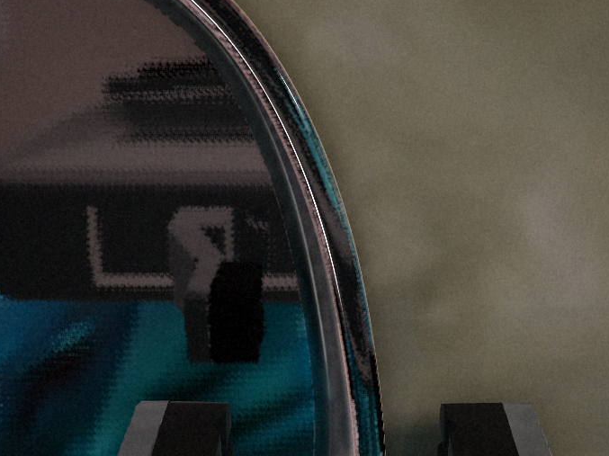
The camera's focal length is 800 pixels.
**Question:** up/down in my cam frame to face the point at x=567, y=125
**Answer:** up

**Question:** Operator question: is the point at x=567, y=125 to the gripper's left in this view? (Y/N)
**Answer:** N

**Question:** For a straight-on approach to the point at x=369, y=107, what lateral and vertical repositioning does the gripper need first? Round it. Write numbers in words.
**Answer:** right by one centimetre; up by five centimetres

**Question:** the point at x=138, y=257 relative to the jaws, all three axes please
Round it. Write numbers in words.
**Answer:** left by four centimetres; up by two centimetres; forward by two centimetres

